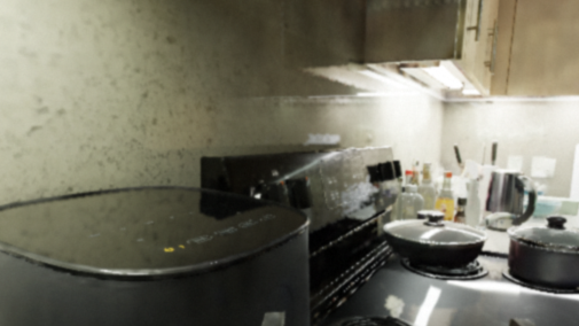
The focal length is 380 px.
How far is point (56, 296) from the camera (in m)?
0.249
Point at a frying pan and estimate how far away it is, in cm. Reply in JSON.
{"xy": [441, 258], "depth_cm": 91.1}
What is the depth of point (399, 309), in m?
0.738
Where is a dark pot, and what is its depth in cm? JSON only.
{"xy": [576, 271], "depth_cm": 81.0}
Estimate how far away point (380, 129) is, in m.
1.383
